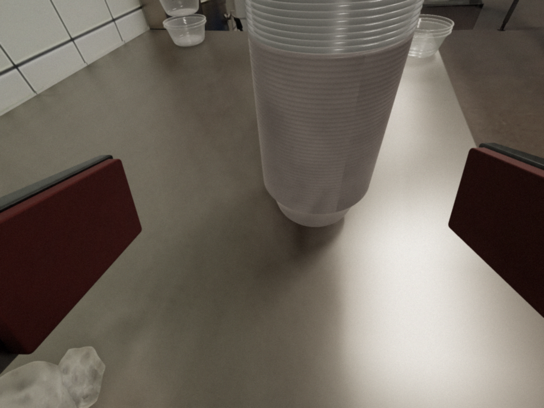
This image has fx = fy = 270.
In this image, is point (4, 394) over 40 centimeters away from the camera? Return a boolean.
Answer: False
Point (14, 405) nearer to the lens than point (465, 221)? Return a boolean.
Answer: False
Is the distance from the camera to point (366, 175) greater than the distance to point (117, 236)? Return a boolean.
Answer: True
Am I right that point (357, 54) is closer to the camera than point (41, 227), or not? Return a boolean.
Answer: False
